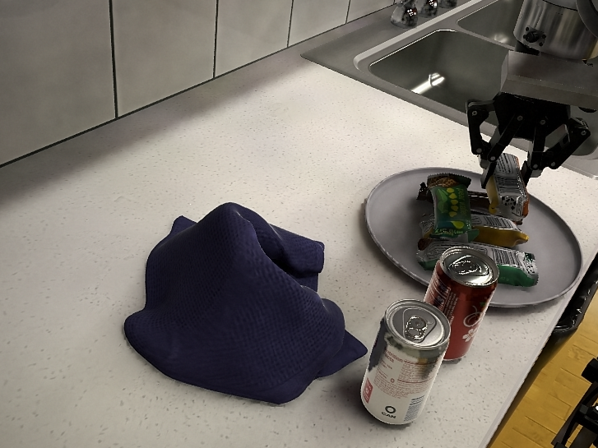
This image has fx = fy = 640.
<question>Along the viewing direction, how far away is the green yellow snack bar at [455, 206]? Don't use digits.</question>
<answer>Thirty inches</answer>
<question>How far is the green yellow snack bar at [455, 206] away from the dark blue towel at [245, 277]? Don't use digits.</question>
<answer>Thirteen inches</answer>
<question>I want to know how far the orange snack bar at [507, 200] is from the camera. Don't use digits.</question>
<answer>Twenty-eight inches</answer>
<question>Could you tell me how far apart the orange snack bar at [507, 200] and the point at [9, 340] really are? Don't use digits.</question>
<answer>Twenty-one inches</answer>
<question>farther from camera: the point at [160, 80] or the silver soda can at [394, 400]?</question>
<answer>The point at [160, 80]</answer>
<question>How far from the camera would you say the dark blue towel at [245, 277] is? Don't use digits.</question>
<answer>Twenty-one inches</answer>
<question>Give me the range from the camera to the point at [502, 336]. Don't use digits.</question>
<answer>Twenty-six inches</answer>
